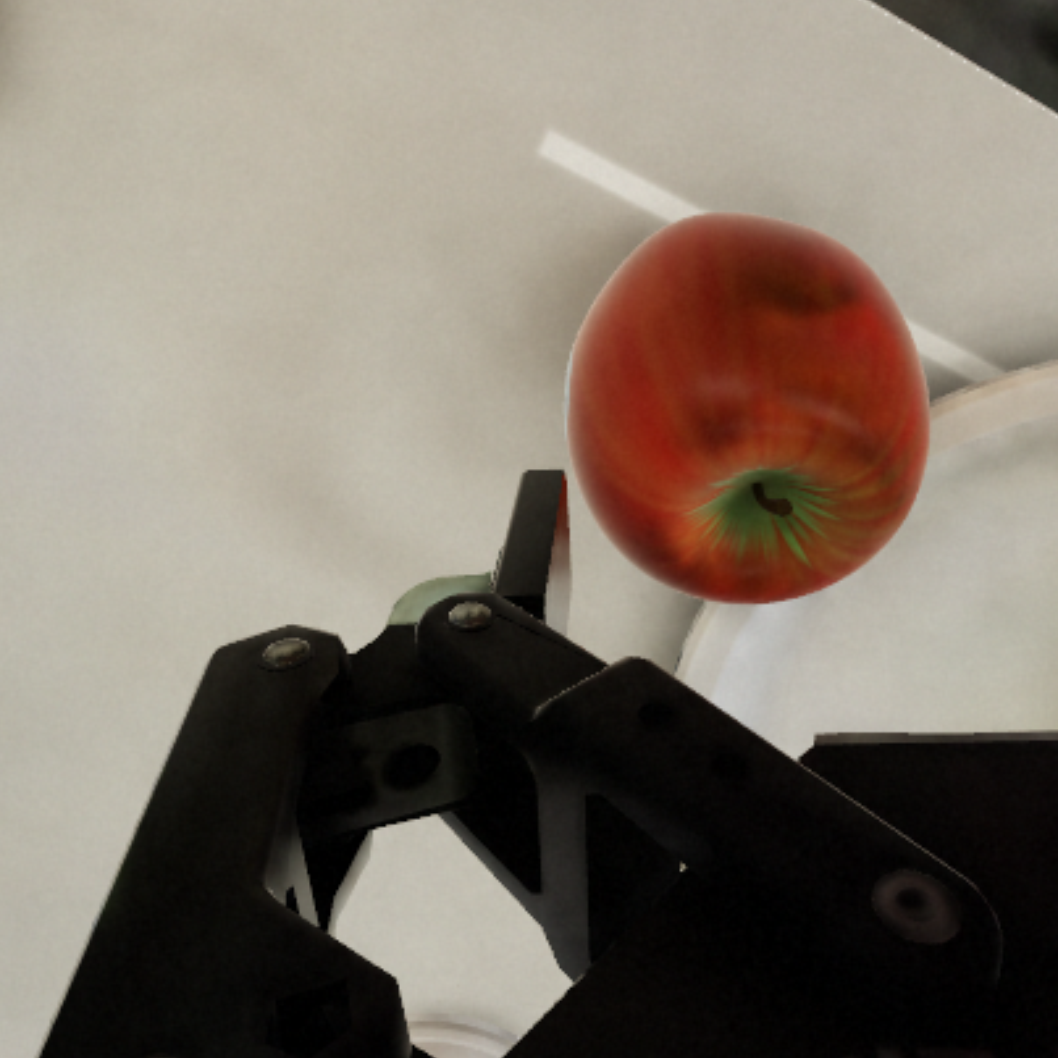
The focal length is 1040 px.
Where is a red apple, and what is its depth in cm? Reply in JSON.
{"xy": [794, 452], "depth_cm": 17.2}
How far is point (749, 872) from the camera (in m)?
0.076
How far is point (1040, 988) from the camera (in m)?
0.072
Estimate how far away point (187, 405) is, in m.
0.248
